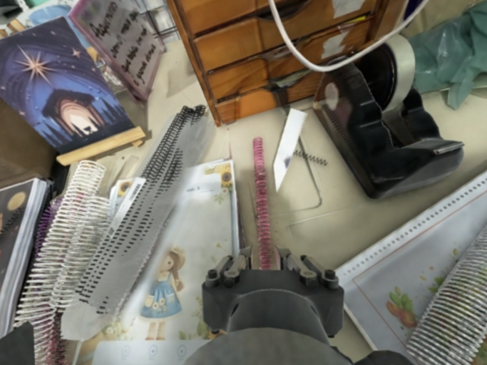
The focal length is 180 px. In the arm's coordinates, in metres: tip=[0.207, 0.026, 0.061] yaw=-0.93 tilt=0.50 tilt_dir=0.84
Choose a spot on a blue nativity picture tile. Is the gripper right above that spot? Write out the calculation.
Blue nativity picture tile: pixel (70, 84)
Going straight down, the gripper lands at: (264, 249)
Gap right in the image: about -0.282 m
Gap up in the image: about 0.244 m
Image right, in the arm's axes = (cos(yaw), sin(yaw)) = (cos(-0.93), sin(-0.93)) = (0.598, -0.802)
Image up, in the arm's axes = (-sin(yaw), cos(yaw)) = (0.802, 0.598)
Move = gap right * image right + gap up * image up = -0.282 * (0.598, -0.802) + 0.244 * (0.802, 0.598) = (0.027, 0.372) m
Target = tip + move = (0.207, 0.026) + (0.027, 0.372) = (0.234, 0.398) m
Distance to move = sqrt(0.027^2 + 0.372^2) = 0.373 m
Lined up (within 0.02 m)? 0.373 >= 0.02, so no
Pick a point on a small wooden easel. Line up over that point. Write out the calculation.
Small wooden easel: pixel (119, 140)
Going straight down, the gripper lands at: (264, 249)
Gap right in the image: about -0.260 m
Gap up in the image: about 0.205 m
Image right, in the arm's axes = (cos(yaw), sin(yaw)) = (cos(-0.93), sin(-0.93)) = (0.598, -0.802)
Image up, in the arm's axes = (-sin(yaw), cos(yaw)) = (0.802, 0.598)
Move = gap right * image right + gap up * image up = -0.260 * (0.598, -0.802) + 0.205 * (0.802, 0.598) = (0.009, 0.331) m
Target = tip + move = (0.207, 0.026) + (0.009, 0.331) = (0.216, 0.357) m
Distance to move = sqrt(0.009^2 + 0.331^2) = 0.331 m
Already lined up (within 0.02 m)? 0.331 >= 0.02, so no
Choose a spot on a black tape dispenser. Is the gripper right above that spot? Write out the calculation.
Black tape dispenser: pixel (393, 143)
Going straight down, the gripper lands at: (264, 249)
Gap right in the image: about 0.177 m
Gap up in the image: about 0.127 m
Image right, in the arm's axes = (cos(yaw), sin(yaw)) = (cos(-0.93), sin(-0.93)) = (0.598, -0.802)
Image up, in the arm's axes = (-sin(yaw), cos(yaw)) = (0.802, 0.598)
Move = gap right * image right + gap up * image up = 0.177 * (0.598, -0.802) + 0.127 * (0.802, 0.598) = (0.208, -0.066) m
Target = tip + move = (0.207, 0.026) + (0.208, -0.066) = (0.415, -0.040) m
Distance to move = sqrt(0.208^2 + (-0.066)^2) = 0.218 m
Lined up (within 0.02 m)? 0.218 >= 0.02, so no
